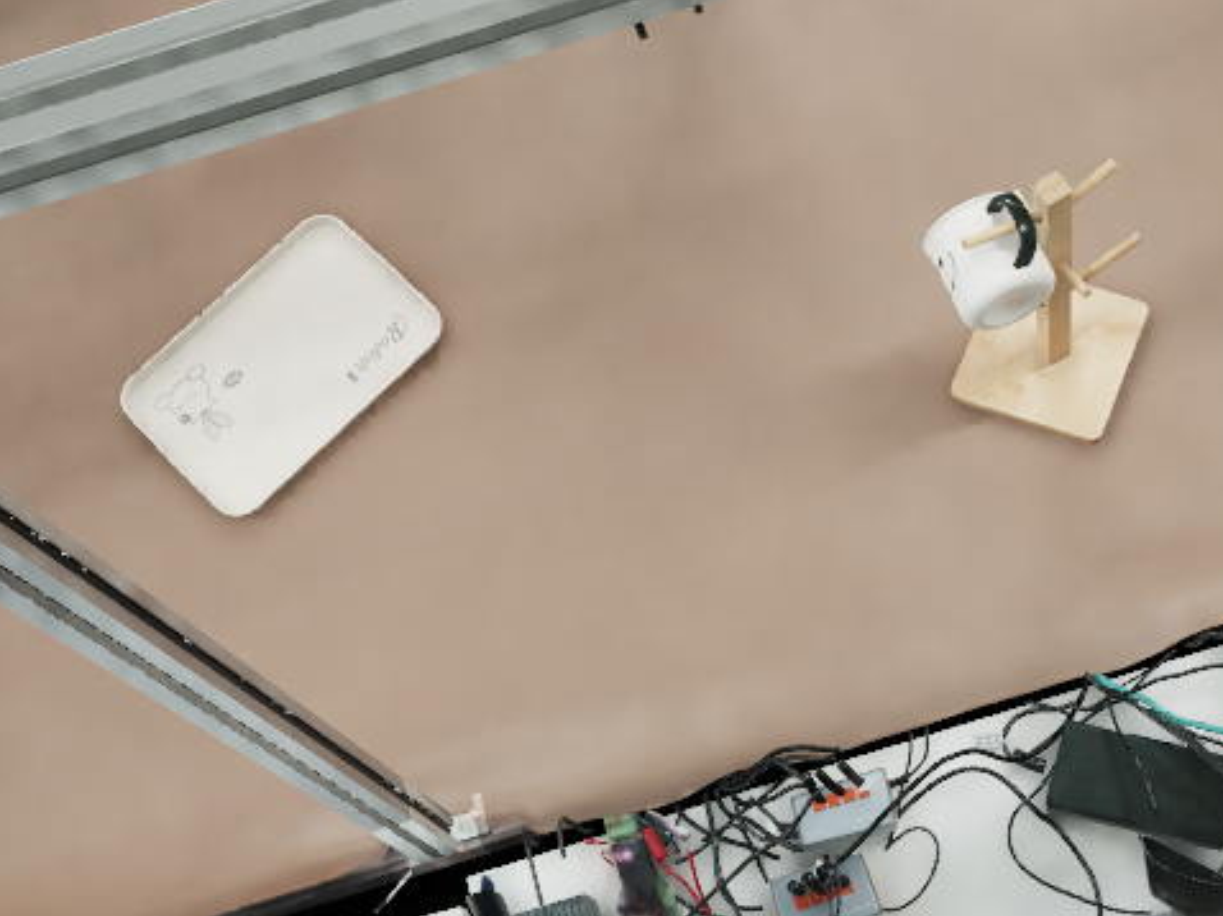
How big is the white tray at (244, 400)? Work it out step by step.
Physical size: about 30.8 cm
Edge pixels: (173, 462), (387, 263)
Apparent size = sqrt((387 - 173)^2 + (462 - 263)^2) = 292 px
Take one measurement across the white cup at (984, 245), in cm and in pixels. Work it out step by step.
Physical size: about 11.7 cm
Edge pixels: (961, 204), (1024, 316)
Apparent size = sqrt((1024 - 961)^2 + (316 - 204)^2) = 129 px
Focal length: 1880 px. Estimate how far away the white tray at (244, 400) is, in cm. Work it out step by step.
Distance = focal length * physical size / apparent size = 1880 * 30.8 / 292 = 198.3 cm
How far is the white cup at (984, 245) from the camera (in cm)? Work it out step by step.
Distance = focal length * physical size / apparent size = 1880 * 11.7 / 129 = 170.5 cm
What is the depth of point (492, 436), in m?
1.950
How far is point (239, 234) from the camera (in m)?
2.074
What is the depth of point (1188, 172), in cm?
195.9
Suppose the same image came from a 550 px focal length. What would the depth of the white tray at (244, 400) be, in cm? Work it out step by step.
Distance = focal length * physical size / apparent size = 550 * 30.8 / 292 = 58.0 cm
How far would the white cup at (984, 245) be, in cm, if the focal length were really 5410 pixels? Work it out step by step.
Distance = focal length * physical size / apparent size = 5410 * 11.7 / 129 = 490.7 cm
